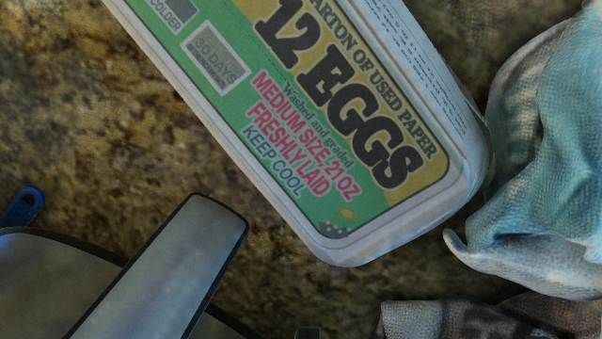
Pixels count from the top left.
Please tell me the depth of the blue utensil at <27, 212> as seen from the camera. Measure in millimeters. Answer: Approx. 342 millimeters
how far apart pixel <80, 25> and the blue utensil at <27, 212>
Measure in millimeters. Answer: Approx. 131 millimeters
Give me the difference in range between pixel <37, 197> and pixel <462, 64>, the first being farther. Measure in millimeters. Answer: Approx. 72 millimeters
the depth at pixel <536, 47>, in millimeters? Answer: Approx. 243 millimeters
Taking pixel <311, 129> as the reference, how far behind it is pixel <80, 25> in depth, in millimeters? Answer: Approx. 70 millimeters
